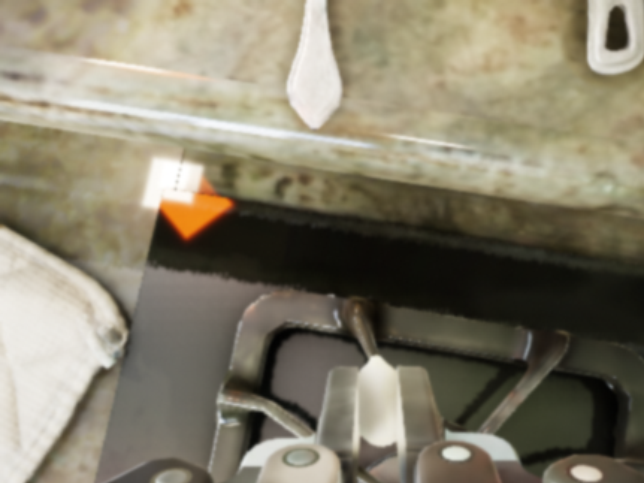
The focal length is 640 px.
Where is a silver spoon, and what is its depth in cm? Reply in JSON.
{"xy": [307, 81], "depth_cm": 21.0}
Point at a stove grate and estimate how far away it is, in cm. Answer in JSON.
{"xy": [541, 359], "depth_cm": 31.3}
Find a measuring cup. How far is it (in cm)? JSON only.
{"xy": [632, 48], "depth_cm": 21.1}
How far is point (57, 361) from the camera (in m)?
0.351
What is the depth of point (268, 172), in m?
0.386
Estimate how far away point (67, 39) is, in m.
0.216
